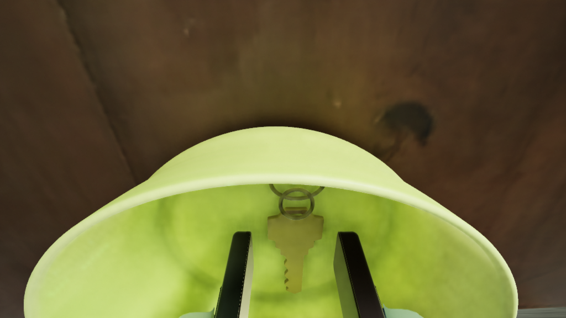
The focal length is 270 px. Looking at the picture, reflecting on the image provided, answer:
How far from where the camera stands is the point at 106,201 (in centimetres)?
10.5

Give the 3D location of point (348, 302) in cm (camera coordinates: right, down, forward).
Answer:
(2.0, 4.5, 8.4)

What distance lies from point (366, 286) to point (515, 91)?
7.6cm

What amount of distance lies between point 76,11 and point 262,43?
0.049 m

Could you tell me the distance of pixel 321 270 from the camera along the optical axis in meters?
0.124

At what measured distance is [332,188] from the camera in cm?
9.9

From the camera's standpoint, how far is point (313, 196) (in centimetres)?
9.8

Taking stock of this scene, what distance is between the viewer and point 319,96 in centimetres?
8.4

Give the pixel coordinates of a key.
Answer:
(308, 231)

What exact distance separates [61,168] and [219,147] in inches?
2.81

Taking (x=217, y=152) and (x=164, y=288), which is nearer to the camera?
(x=217, y=152)

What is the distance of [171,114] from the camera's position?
87 millimetres

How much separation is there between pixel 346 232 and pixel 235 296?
0.043m

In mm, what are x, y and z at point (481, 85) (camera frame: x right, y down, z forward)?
(61, -23, 83)

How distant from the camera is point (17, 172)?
97mm

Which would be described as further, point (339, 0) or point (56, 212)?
point (56, 212)

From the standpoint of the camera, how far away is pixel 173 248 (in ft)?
0.374

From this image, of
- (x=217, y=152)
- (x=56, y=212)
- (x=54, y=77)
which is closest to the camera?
(x=217, y=152)
